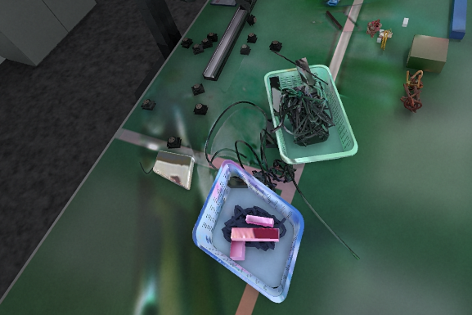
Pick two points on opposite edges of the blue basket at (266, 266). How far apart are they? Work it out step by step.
Actual size: about 36.0 cm
Opposite edges: (207, 197), (295, 262)
Apparent size = sqrt((295 - 207)^2 + (262 - 197)^2) = 109 px
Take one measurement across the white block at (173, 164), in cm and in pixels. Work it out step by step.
Actual size: about 11.2 cm
Opposite edges: (171, 180), (176, 153)
Apparent size = sqrt((176 - 171)^2 + (180 - 153)^2) = 27 px
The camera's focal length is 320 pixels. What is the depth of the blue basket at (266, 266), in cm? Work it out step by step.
Depth = focal length * actual size / apparent size = 320 * 36.0 / 109 = 105.7 cm
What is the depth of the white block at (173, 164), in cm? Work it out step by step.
Depth = focal length * actual size / apparent size = 320 * 11.2 / 27 = 132.7 cm
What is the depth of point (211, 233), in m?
1.09
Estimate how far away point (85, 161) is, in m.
2.27
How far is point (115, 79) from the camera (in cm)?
267.4
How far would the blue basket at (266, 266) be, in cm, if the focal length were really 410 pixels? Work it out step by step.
Depth = focal length * actual size / apparent size = 410 * 36.0 / 109 = 135.4 cm
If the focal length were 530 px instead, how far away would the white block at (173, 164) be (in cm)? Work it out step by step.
Depth = focal length * actual size / apparent size = 530 * 11.2 / 27 = 219.9 cm
